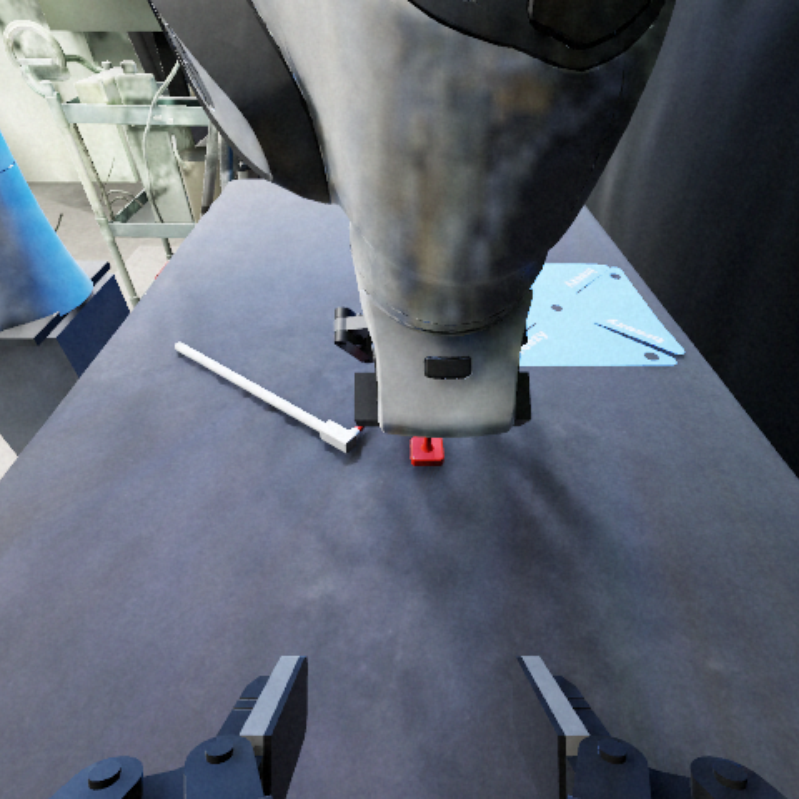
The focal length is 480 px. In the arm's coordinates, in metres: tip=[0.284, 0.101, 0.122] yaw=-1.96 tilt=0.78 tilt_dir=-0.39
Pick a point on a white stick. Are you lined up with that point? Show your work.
White stick: pixel (345, 441)
Where the gripper would land if lowered vertically: (404, 791)
Gap right in the image ≈ -0.045 m
Gap up in the image ≈ 0.212 m
Image right, in the arm's axes = (cos(yaw), sin(yaw)) = (cos(-1.96), sin(-1.96)) = (-0.379, -0.925)
Image up, in the arm's axes = (-sin(yaw), cos(yaw)) = (0.925, -0.379)
Move = gap right · image right + gap up · image up = -0.045 · (-0.379, -0.925) + 0.212 · (0.925, -0.379) = (0.213, -0.039) m
New position = tip + move = (0.284, 0.101) + (0.213, -0.039) = (0.497, 0.062) m
Distance to move = √(0.213² + (-0.039)²) = 0.217 m
Lined up (within 0.02 m)? 0.217 ≥ 0.02, so no
